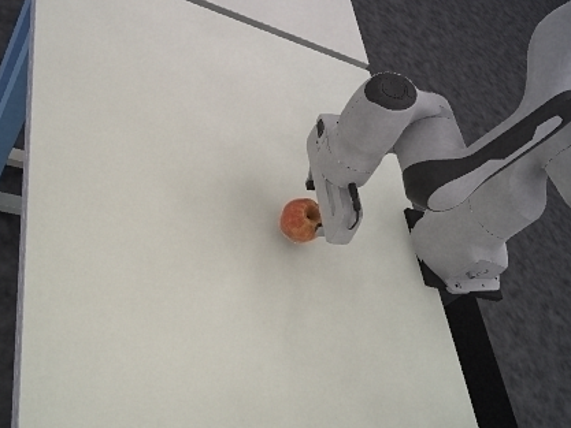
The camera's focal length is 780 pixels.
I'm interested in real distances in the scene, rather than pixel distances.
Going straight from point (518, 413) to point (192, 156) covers 1.83 metres.
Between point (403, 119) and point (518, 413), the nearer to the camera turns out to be point (403, 119).
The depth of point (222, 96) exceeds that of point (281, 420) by 0.32 metres.
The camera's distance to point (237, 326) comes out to 1.15 metres.
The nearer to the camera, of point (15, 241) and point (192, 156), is point (192, 156).
